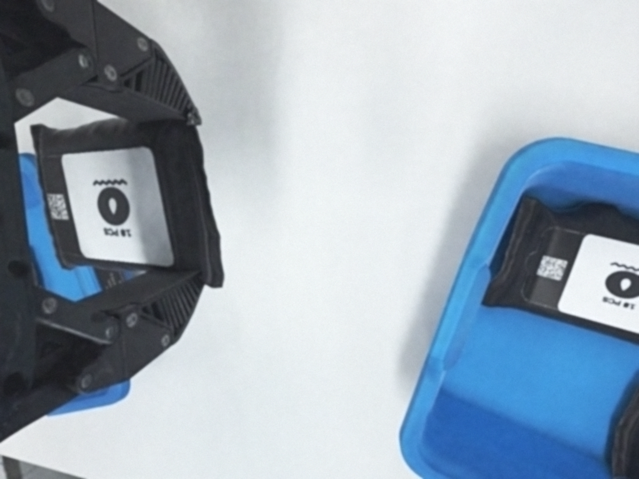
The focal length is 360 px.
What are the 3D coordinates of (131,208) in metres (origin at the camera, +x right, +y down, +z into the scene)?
(-0.087, -0.014, 0.168)

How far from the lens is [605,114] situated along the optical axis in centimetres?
25.0

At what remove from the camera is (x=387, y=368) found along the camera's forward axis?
33.1 centimetres

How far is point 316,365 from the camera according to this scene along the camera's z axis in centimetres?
35.2

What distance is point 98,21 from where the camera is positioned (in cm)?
10.7

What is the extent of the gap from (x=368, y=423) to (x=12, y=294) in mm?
341

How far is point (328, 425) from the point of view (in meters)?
0.361

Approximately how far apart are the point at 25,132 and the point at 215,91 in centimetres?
24.7

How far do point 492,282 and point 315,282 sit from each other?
149mm

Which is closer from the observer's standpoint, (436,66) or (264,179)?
(436,66)

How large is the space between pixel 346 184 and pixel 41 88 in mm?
242

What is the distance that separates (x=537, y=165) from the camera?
0.647 ft

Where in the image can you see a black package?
[143,194]

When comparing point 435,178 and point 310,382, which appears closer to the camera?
point 435,178

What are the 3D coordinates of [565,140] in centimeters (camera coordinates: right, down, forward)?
(13.0, -5.2, 19.2)

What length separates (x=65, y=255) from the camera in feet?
0.665

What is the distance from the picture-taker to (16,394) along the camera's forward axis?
68 mm
